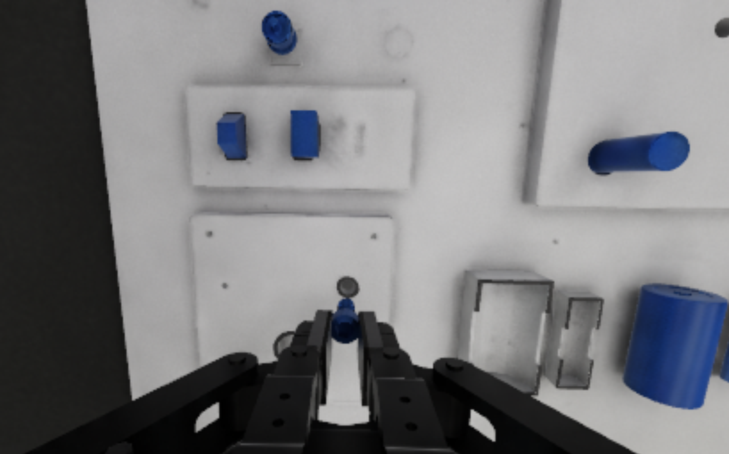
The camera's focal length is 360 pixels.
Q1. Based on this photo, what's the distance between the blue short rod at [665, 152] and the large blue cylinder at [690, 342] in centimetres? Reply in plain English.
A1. Around 10.1 cm, point to point.

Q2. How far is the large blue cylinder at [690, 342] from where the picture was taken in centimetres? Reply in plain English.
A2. Around 18.9 cm.

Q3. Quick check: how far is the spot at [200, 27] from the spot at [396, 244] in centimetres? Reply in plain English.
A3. Best guess: 15.3 cm.

